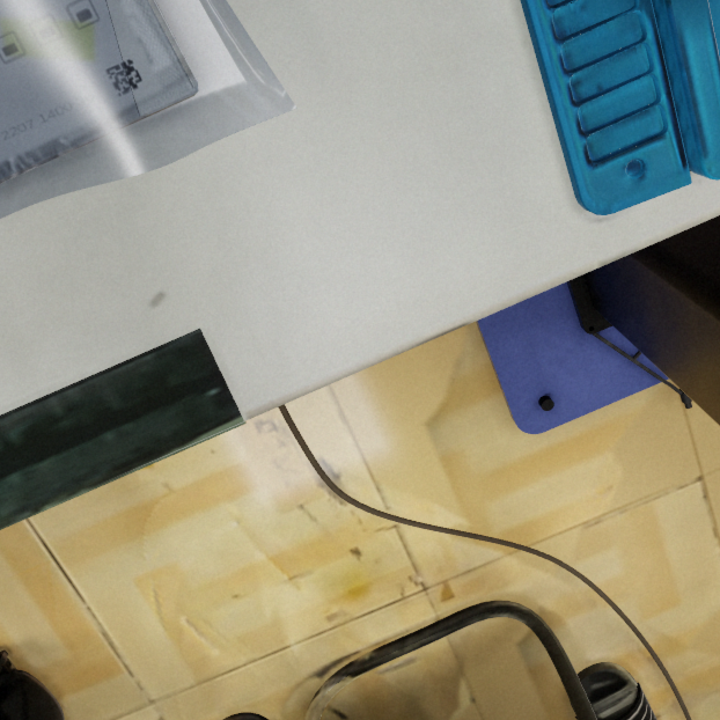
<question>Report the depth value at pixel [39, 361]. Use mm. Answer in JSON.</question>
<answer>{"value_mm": 175}</answer>
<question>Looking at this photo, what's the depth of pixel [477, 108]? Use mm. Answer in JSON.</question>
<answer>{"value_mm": 167}</answer>
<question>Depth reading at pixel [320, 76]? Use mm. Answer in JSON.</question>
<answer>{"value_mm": 159}</answer>
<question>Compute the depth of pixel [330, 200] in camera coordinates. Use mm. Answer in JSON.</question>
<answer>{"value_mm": 171}</answer>
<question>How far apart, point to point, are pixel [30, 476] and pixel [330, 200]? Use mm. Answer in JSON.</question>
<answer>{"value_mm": 88}</answer>
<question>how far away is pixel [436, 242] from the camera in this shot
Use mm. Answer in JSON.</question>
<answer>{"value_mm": 179}</answer>
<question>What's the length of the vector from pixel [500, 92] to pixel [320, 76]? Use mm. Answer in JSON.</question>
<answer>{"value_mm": 36}</answer>
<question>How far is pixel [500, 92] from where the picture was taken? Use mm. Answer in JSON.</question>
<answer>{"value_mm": 167}</answer>
